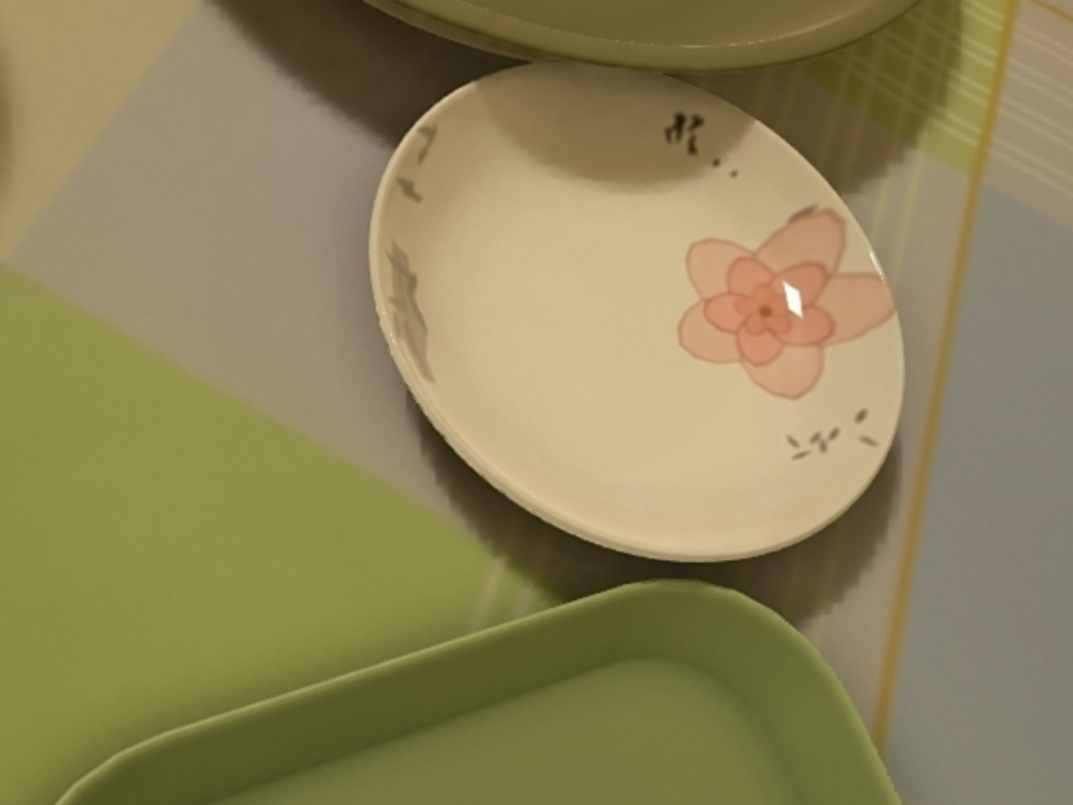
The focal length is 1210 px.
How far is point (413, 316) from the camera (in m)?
0.20
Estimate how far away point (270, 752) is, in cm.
17.2
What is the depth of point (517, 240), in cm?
22.8
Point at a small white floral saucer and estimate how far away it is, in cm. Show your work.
Pixel: (672, 302)
Edges: (432, 106), (840, 514)
Size in pixels = sqrt((840 - 432)^2 + (514 - 106)^2) = 577 px
Actual size ≈ 10.0 cm
Depth = focal length * actual size / size in pixels = 1210 * 10.0 / 577 = 21.0 cm
